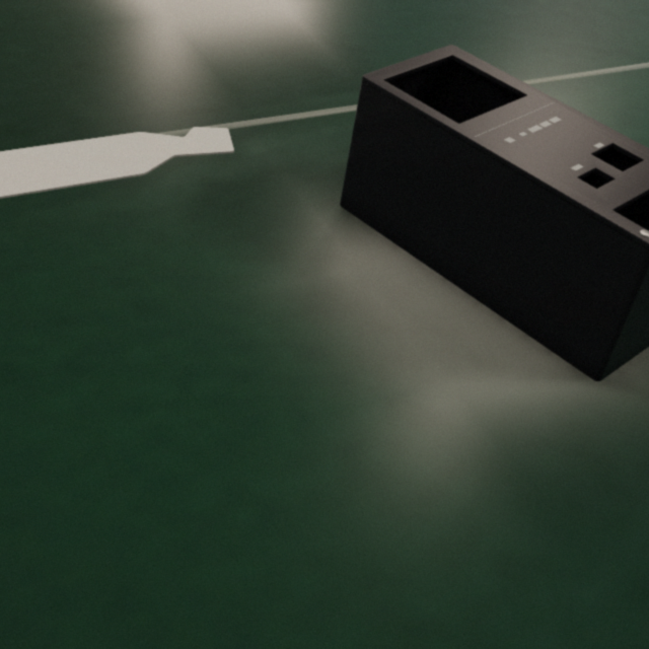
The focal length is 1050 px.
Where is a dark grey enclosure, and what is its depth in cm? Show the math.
Pixel: (478, 158)
Opposite edges: (469, 295), (569, 106)
Size in the image = sqrt((569 - 469)^2 + (295 - 106)^2) = 214 px
Actual size: about 5.8 cm
Depth = focal length * actual size / size in the image = 1050 * 5.8 / 214 = 28.5 cm
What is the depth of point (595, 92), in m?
0.40
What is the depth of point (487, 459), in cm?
24.6
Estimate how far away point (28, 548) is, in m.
0.21
